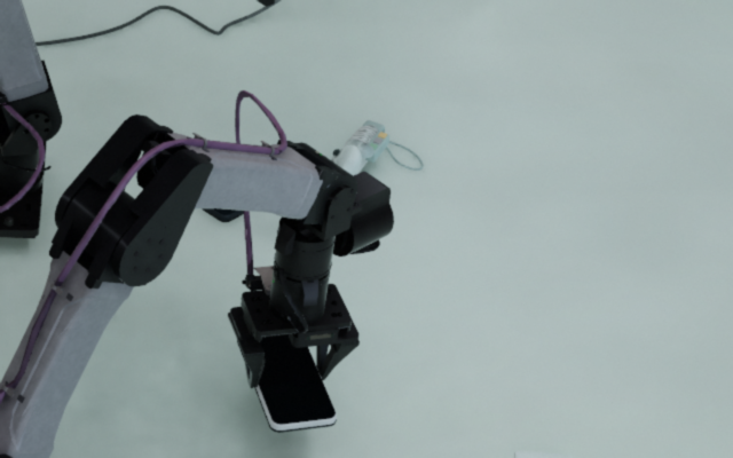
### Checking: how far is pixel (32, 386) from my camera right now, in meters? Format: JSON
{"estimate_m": 1.55}

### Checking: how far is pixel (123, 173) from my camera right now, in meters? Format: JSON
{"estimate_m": 1.57}

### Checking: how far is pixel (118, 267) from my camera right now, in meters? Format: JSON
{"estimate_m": 1.50}

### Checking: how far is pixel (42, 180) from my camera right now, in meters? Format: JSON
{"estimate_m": 2.15}

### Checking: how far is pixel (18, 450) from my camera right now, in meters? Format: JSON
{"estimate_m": 1.56}

